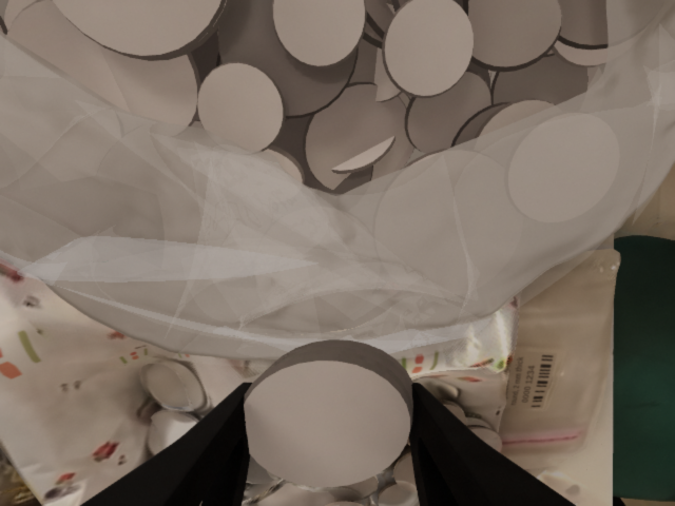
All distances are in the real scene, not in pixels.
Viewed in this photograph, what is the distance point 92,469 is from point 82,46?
0.631 feet

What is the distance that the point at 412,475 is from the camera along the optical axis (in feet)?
0.79

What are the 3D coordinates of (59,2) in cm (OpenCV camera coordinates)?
(-8.5, -7.6, 11.1)

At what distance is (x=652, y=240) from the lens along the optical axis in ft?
1.77

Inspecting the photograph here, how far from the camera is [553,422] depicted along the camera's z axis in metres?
0.25

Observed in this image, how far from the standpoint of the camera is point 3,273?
0.13 metres

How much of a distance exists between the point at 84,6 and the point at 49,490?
0.680 ft

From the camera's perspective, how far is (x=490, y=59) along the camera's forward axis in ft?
0.41

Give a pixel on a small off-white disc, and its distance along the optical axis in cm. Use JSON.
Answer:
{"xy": [424, 41], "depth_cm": 11.8}

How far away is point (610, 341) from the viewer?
22.4 cm

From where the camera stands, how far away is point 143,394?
20.5 centimetres

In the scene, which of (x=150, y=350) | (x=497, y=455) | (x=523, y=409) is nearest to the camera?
(x=497, y=455)

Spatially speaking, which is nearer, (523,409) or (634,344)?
(523,409)

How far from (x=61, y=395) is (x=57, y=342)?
0.04 m

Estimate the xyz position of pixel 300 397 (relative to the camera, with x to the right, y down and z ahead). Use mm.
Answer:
(-10, 38, 96)

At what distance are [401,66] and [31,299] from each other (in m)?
0.15

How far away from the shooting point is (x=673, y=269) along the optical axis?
0.53 meters

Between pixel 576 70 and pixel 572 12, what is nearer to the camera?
pixel 572 12
